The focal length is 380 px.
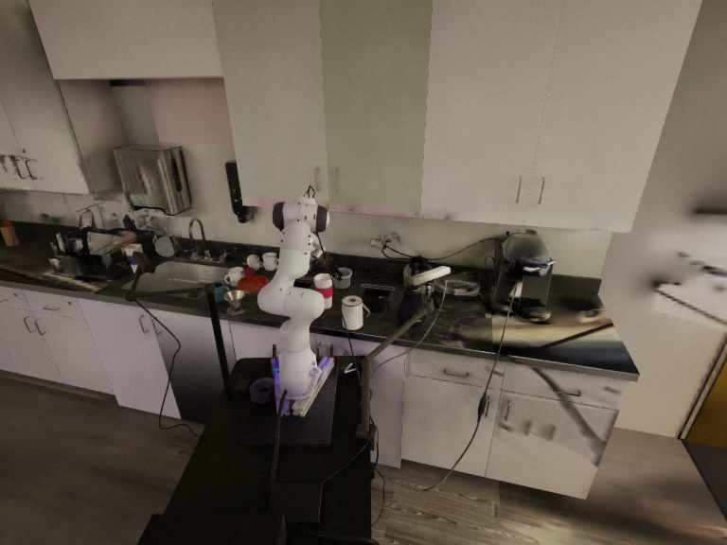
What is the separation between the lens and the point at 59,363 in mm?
2454

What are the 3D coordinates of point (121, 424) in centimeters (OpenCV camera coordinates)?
(-148.2, 93.1, 235.1)

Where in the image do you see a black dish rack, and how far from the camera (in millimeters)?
(67, 265), 2159 millimeters

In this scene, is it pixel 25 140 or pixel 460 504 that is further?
pixel 25 140

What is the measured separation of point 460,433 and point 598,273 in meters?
1.06

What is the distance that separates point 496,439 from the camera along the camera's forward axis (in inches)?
69.80

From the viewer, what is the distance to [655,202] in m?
1.74

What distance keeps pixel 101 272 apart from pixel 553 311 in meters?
2.49

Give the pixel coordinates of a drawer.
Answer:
(564, 383)

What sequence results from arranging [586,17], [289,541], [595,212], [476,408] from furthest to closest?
[476,408] > [595,212] > [586,17] > [289,541]

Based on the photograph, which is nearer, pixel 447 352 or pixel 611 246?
pixel 447 352

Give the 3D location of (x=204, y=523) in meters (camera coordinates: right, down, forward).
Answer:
(-0.412, 0.653, 0.997)

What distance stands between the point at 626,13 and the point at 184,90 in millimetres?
2023

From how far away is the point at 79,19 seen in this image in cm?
172.8

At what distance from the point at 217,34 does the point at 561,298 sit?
200.6cm

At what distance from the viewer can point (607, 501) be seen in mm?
1885

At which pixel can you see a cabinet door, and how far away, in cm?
[366, 167], 167.2 cm

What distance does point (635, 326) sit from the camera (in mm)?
2000

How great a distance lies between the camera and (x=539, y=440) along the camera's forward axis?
67.35 inches

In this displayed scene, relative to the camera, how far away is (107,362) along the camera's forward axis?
2312 mm
